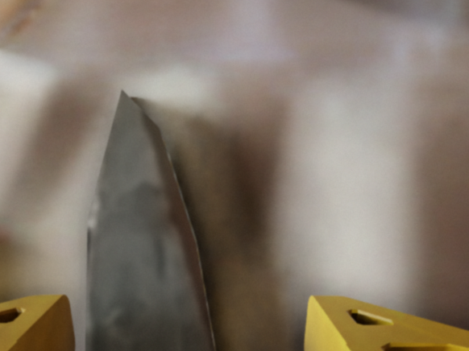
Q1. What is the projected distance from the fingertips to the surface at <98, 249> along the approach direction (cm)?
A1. Depth-wise, along the approach, the surface at <98, 249> lies in front of the fingers by 0.9 centimetres.

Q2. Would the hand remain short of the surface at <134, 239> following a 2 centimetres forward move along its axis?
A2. Nope

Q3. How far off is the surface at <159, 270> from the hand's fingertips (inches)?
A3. From the end effector fingertips to the surface at <159, 270> it is 0.4 inches.

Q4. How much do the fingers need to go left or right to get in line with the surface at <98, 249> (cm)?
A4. The arm's lateral step to align the jaws with the surface at <98, 249> is 1.6 centimetres left.

